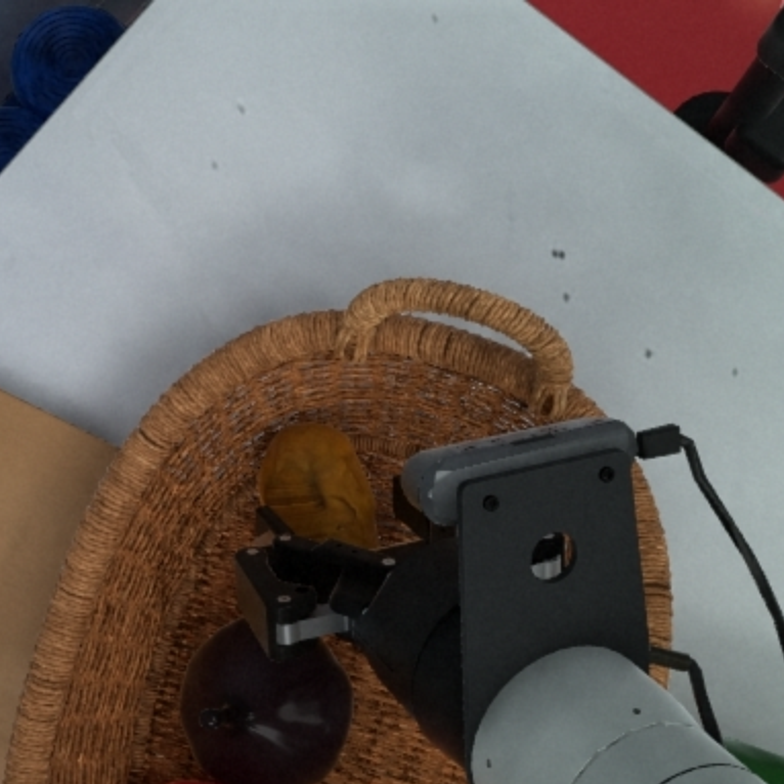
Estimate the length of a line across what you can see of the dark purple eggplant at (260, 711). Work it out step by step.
Physical span ≈ 8.4 cm
Endpoints: (180, 690), (347, 734)
Span in pixels = √((347 - 180)² + (734 - 690)²) = 173 px
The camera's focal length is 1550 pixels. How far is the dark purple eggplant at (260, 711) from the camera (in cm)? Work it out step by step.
Depth = focal length · physical span / span in pixels = 1550 · 8.4 / 173 = 75.3 cm
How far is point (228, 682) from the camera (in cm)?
71.5
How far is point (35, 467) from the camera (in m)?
0.807
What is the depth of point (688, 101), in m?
0.976
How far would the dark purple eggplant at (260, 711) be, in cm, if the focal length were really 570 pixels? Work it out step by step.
Depth = focal length · physical span / span in pixels = 570 · 8.4 / 173 = 27.7 cm
